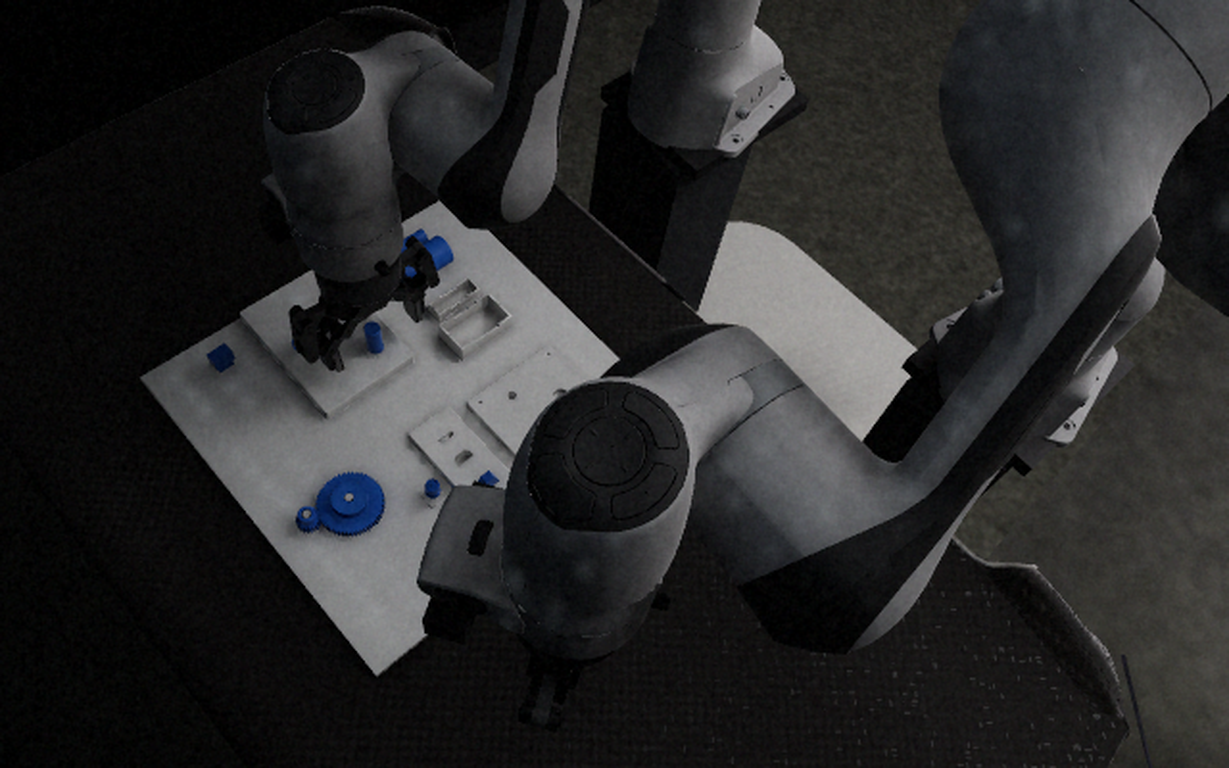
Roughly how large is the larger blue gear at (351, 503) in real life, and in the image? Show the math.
True size ≈ 5.9 cm
Edge pixels: (320, 514), (383, 493)
Apparent size = √((383 - 320)² + (514 - 493)²) = 66 px
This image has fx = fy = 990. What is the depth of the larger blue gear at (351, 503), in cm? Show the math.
Depth = focal length × true size / apparent size = 990 × 5.9 / 66 = 88.5 cm
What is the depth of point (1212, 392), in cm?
211.5
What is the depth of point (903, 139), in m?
2.394
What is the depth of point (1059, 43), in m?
0.411
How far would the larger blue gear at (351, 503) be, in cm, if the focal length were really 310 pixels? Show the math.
Depth = focal length × true size / apparent size = 310 × 5.9 / 66 = 27.7 cm
